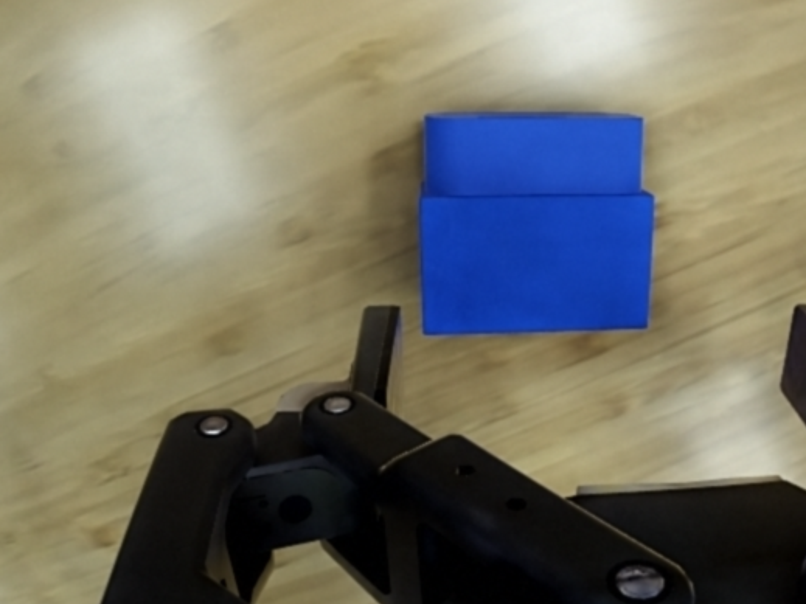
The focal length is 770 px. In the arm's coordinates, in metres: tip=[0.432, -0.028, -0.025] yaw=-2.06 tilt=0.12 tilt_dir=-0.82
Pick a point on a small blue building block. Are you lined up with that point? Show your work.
Small blue building block: at (502, 210)
Where the gripper would land: (568, 282)
Offset right in the picture ≈ -0.018 m
Offset up in the picture ≈ 0.020 m
Picture right, in the arm's axes = (cos(yaw), sin(yaw)) = (cos(-2.06), sin(-2.06)) = (-0.470, -0.883)
Picture up, in the arm's axes = (-sin(yaw), cos(yaw)) = (0.883, -0.470)
Move = offset right * picture right + offset up * picture up = -0.018 * (-0.470, -0.883) + 0.020 * (0.883, -0.470) = (0.026, 0.006) m
New position = tip + move = (0.432, -0.028) + (0.026, 0.006) = (0.458, -0.022) m
Length of the move = sqrt(0.026^2 + 0.006^2) = 0.027 m
Lined up (within 0.02 m)? 0.027 >= 0.02, so no
